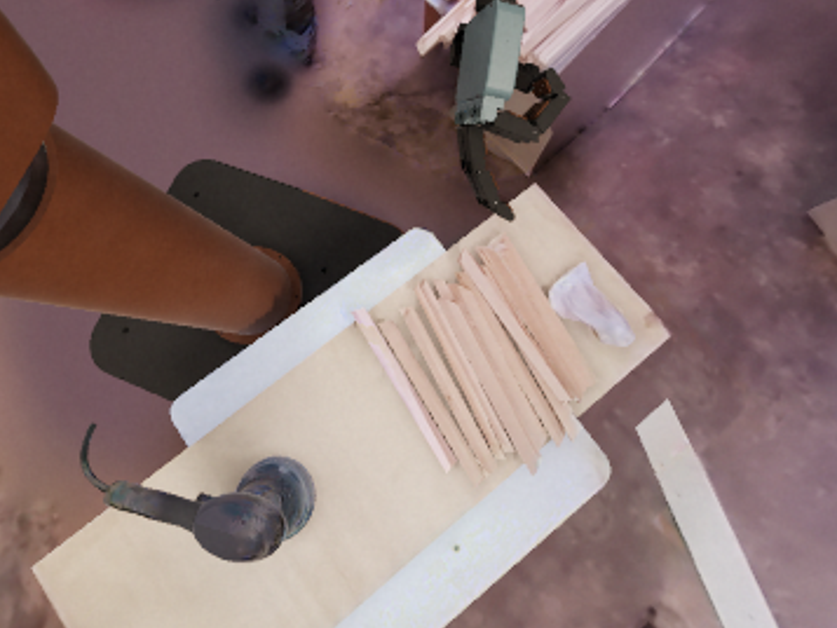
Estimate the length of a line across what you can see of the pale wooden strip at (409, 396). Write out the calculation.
Physical size ≈ 27.9 cm
Edge pixels: (357, 309), (452, 467)
Apparent size = √((452 − 357)² + (467 − 309)²) = 184 px
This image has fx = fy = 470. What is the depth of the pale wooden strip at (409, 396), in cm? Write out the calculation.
Distance = focal length × physical size ÷ apparent size = 470 × 27.9 ÷ 184 = 71.3 cm
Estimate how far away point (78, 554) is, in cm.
67.5
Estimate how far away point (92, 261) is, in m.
0.413
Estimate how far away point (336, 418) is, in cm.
72.0
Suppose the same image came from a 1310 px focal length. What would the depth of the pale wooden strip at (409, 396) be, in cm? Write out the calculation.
Distance = focal length × physical size ÷ apparent size = 1310 × 27.9 ÷ 184 = 198.6 cm
